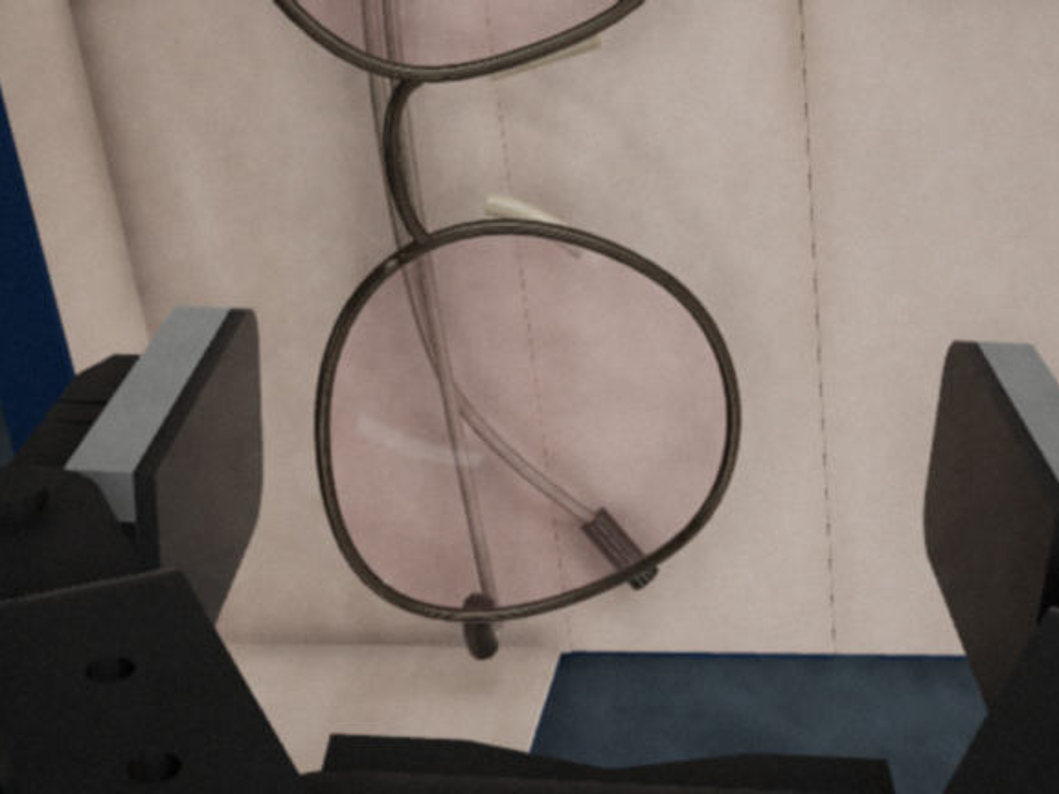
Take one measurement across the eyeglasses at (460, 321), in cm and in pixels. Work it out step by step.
Actual size ≈ 4.4 cm
Edge pixels: (329, 334), (700, 299)
Size in pixels = √((700 - 329)² + (334 - 299)²) = 373 px
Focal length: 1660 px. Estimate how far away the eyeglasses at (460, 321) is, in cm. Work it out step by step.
Distance = focal length · actual size / size in pixels = 1660 · 4.4 / 373 = 19.6 cm
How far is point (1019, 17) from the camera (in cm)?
18.7
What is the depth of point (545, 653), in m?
0.236
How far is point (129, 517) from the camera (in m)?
0.120
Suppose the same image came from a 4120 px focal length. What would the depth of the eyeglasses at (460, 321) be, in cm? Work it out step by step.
Distance = focal length · actual size / size in pixels = 4120 · 4.4 / 373 = 48.6 cm
